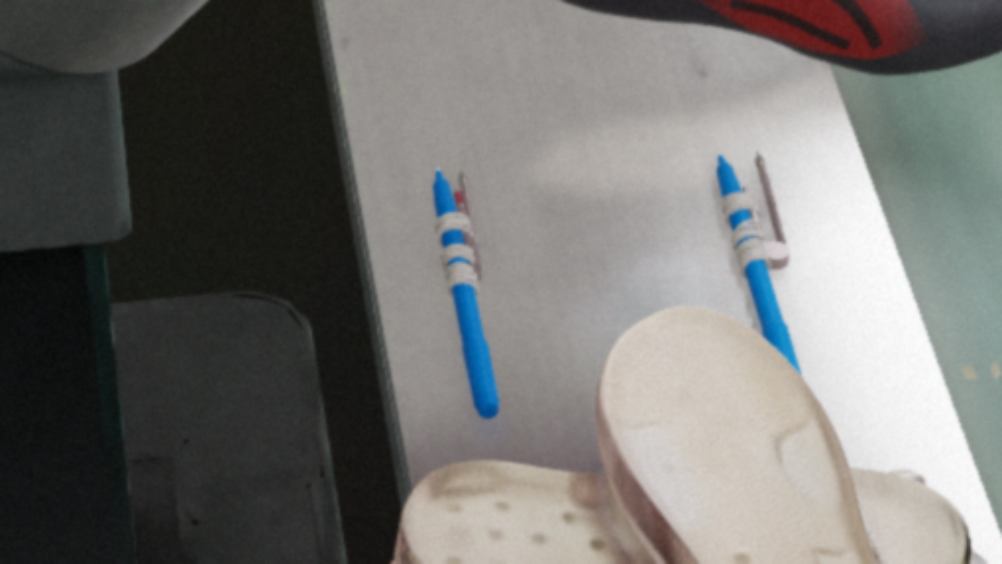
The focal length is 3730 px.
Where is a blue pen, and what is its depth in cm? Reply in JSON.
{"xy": [751, 254], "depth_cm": 165.3}
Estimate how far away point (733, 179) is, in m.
1.70
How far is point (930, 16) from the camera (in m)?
1.71
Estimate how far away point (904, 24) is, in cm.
171.2
